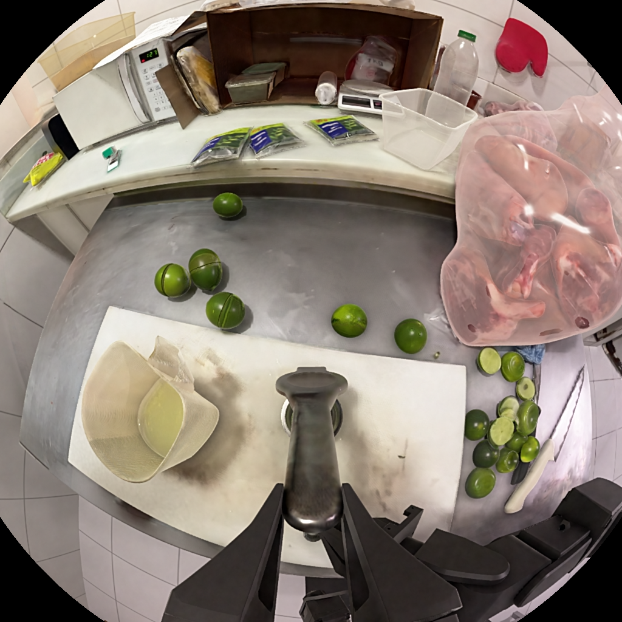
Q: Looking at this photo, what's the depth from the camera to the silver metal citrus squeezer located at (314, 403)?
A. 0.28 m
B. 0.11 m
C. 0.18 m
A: C
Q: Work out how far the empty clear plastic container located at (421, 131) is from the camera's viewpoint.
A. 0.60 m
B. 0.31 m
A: B
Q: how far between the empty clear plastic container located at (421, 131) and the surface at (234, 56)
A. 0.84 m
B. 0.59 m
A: B
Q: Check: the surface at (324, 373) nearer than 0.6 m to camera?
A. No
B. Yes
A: B
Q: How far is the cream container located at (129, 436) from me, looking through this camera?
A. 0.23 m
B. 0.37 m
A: A
